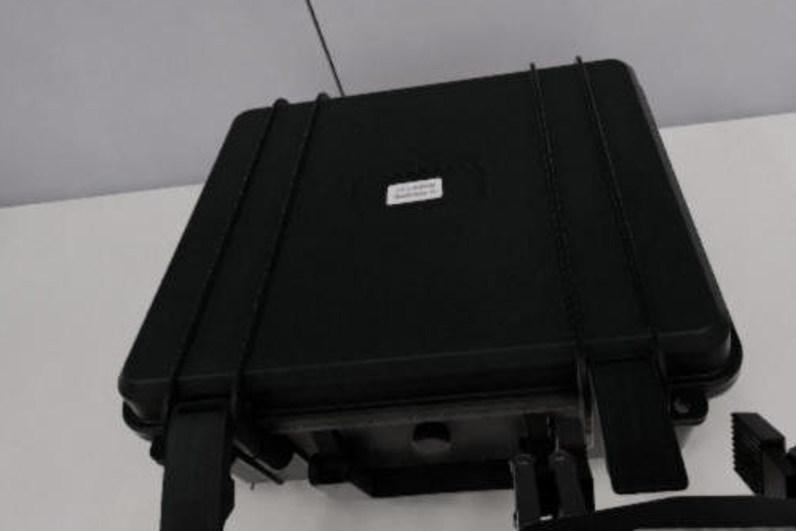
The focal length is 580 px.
**Question:** I want to touch the black box seen at (346, 346). How should I move, in my own frame? Use mm.
**Answer:** left 114, up 12, forward 61

